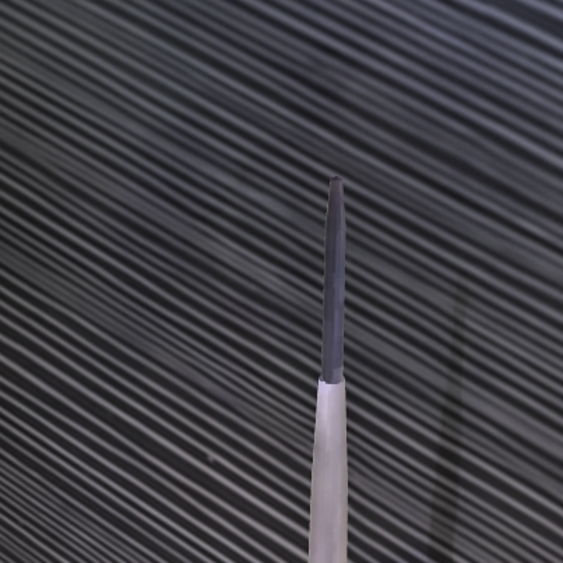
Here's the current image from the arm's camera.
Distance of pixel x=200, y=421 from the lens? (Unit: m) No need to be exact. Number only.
0.15

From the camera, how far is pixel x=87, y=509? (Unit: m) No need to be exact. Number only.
0.17

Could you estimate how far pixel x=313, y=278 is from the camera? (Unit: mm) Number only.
138

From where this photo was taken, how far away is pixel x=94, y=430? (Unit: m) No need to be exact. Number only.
0.16

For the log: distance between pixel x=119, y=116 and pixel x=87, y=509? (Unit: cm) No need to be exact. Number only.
7

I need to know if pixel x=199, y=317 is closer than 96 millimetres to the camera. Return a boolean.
False

